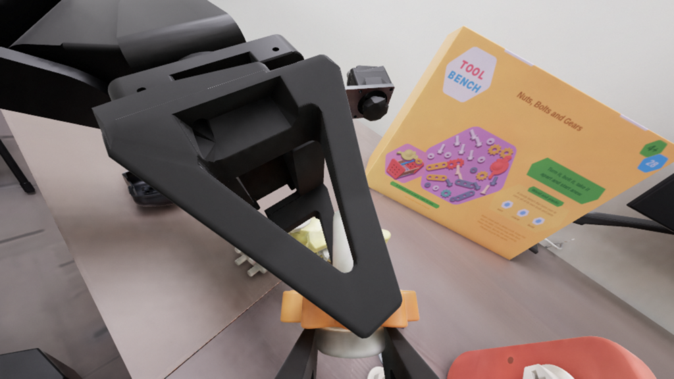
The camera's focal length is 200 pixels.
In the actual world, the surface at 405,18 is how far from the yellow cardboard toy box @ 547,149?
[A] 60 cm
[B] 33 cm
[A]
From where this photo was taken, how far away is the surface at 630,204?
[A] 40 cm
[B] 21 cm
[A]
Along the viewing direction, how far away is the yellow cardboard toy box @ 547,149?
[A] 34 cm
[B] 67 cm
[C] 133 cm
[A]
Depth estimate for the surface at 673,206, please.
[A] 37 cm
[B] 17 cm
[A]
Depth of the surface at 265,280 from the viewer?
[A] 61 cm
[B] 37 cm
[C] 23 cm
[C]
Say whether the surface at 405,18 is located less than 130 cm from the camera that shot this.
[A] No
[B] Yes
[B]
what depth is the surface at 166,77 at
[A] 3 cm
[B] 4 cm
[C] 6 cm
[C]
